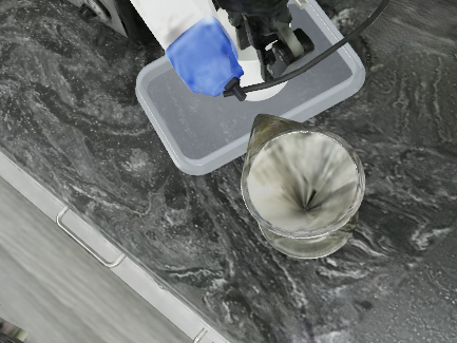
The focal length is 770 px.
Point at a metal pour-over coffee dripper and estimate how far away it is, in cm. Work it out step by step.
Location: (291, 185)
Opposite edges: (242, 166), (362, 196)
Apparent size = √((362 − 242)² + (196 − 166)²) = 124 px
Actual size ≈ 11.0 cm
Distance from the camera = focal length × actual size / apparent size = 770 × 11.0 / 124 = 68.3 cm
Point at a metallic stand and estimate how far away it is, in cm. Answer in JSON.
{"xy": [322, 243], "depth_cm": 75.3}
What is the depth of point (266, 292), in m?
0.751
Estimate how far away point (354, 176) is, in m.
0.689
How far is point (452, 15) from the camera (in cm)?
80.3
